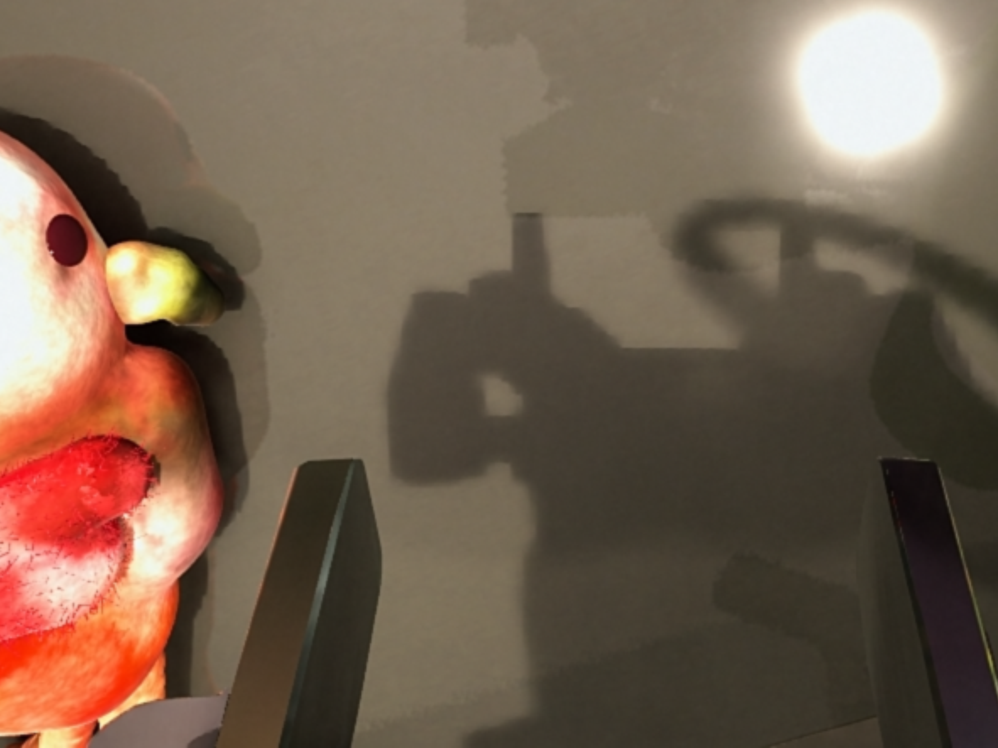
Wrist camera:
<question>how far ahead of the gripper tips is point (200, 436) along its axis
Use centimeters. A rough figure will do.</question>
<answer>Approximately 11 centimetres</answer>
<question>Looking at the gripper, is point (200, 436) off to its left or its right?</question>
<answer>Left</answer>
